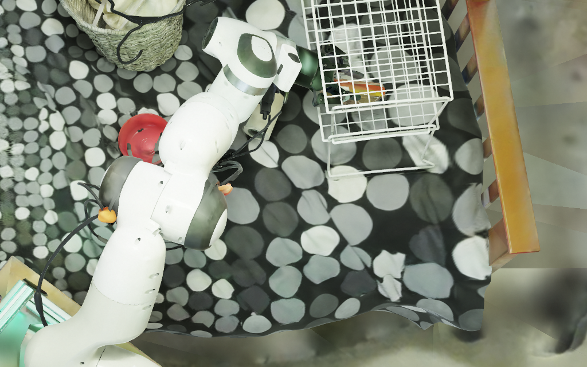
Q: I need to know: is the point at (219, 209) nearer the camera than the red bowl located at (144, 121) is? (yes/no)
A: Yes.
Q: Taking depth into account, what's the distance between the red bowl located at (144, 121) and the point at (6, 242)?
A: 1.3 feet.
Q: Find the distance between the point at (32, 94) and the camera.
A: 8.2 feet.
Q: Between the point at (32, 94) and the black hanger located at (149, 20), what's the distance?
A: 1.2 feet.
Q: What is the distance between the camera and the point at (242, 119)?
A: 7.2 feet.
